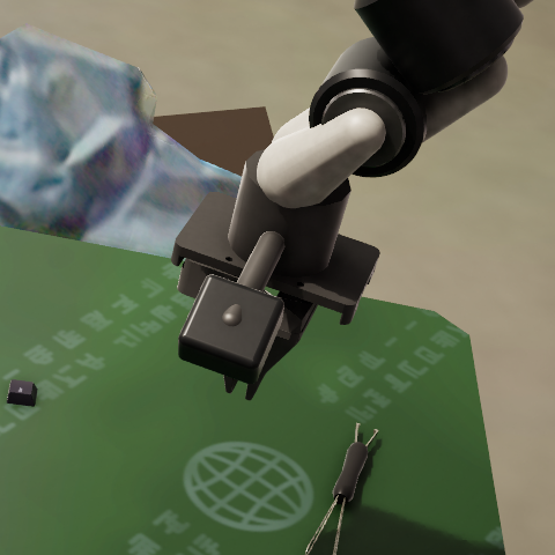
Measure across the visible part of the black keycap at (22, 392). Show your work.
Real size ~ 1.9 cm
Edge pixels: (8, 390), (36, 395)
Apparent size = sqrt((36 - 8)**2 + (395 - 390)**2) = 28 px
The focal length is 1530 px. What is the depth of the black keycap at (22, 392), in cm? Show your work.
Distance = focal length * real size / apparent size = 1530 * 1.9 / 28 = 103.8 cm
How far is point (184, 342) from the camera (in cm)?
74.0
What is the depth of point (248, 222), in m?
0.798
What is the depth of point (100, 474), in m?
0.961
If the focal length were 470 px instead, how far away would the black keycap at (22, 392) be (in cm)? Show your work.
Distance = focal length * real size / apparent size = 470 * 1.9 / 28 = 31.9 cm
